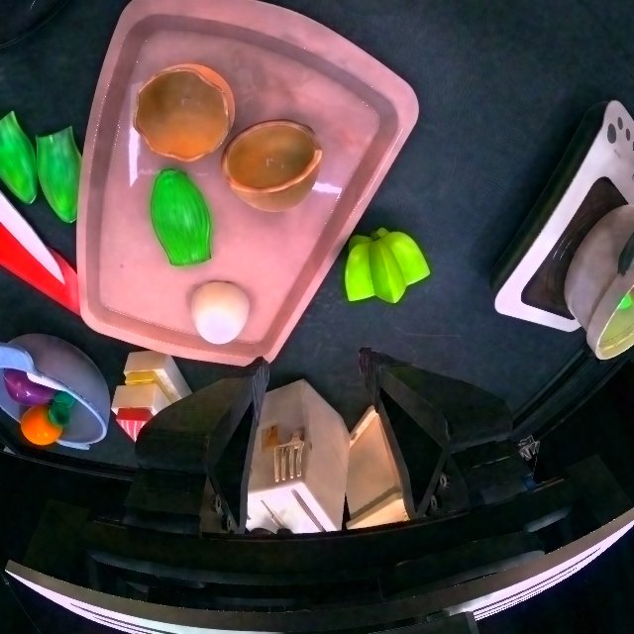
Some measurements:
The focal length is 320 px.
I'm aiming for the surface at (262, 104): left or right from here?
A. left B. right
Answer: A
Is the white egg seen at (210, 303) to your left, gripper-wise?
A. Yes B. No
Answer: A
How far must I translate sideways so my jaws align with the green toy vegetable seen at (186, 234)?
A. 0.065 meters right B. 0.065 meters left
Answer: B
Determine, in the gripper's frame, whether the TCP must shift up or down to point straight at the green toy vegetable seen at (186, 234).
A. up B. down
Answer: A
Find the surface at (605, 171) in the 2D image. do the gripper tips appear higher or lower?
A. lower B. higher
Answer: A
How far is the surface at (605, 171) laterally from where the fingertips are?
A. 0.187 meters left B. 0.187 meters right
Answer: B
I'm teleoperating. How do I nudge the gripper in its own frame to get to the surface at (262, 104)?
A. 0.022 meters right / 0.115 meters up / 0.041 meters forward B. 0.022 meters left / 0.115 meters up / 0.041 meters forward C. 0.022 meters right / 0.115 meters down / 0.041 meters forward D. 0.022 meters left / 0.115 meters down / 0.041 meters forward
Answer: B
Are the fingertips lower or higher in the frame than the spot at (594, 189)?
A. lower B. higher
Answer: A
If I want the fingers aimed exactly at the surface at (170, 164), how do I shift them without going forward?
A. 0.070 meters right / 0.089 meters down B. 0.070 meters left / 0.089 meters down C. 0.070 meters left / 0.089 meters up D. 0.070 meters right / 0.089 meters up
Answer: C
